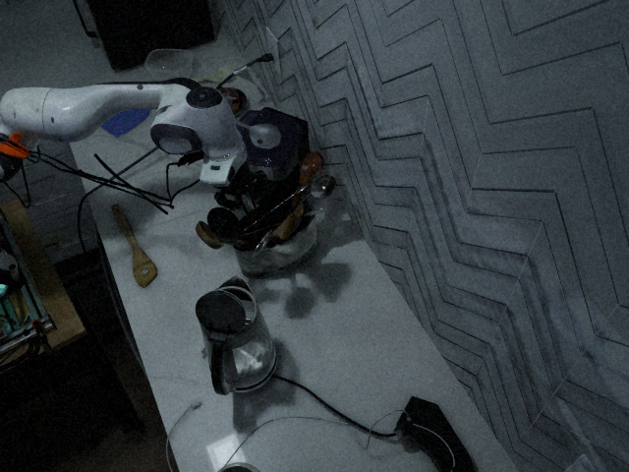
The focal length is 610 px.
Prompt: Camera distance of the glass kettle near column 251, row 350? Tell me briefly.
Response: 1.27 meters, roughly.

Prompt: So how far away from us is the spot at pixel column 593, row 265 in this picture? Tell me briefly.
Response: 0.79 meters from the camera.

Prompt: Estimate how far from the lens the spot at pixel column 150, row 292 is. Tell me briefly.
Response: 1.56 meters, roughly.

Prompt: What depth does the camera see the black block near column 422, row 419 at? Tell me briefly.
Response: I'd estimate 1.30 meters.

